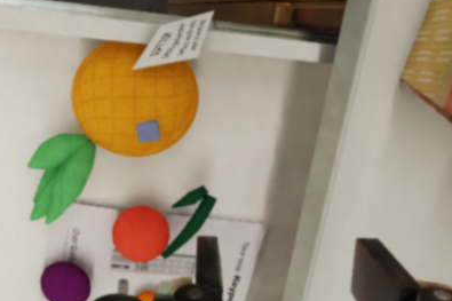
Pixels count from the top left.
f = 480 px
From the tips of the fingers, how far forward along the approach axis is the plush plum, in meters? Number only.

0.226

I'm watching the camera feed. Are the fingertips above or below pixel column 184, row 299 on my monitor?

above

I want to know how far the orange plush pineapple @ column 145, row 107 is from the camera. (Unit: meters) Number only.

0.337

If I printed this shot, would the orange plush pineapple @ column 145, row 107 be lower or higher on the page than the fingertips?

higher

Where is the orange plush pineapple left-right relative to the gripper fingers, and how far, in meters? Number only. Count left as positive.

+0.065

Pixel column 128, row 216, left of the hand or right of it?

left

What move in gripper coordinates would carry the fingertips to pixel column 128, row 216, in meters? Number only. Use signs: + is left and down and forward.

(+0.088, +0.078, +0.240)

